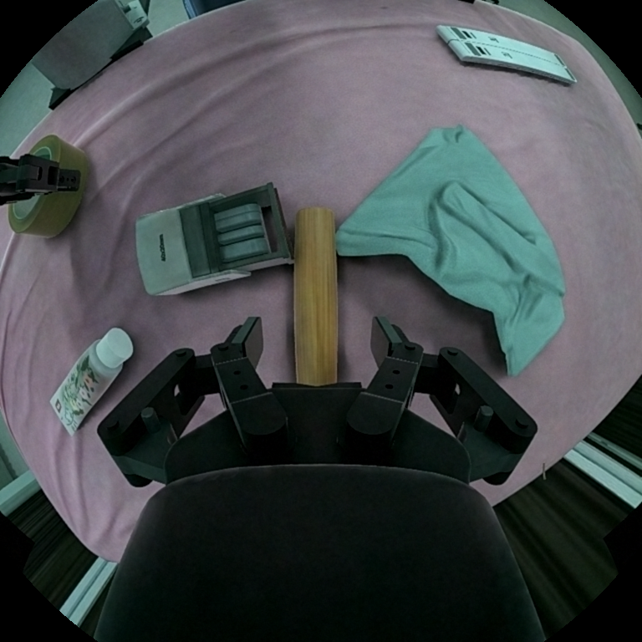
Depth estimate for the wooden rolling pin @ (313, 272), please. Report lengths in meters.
0.168
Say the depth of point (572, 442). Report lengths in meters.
0.225
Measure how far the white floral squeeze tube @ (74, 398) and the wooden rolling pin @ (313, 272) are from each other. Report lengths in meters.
0.260
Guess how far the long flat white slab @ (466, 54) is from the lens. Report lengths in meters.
0.158
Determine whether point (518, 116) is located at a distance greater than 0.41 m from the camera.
No
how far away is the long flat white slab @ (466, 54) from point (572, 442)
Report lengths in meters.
0.497
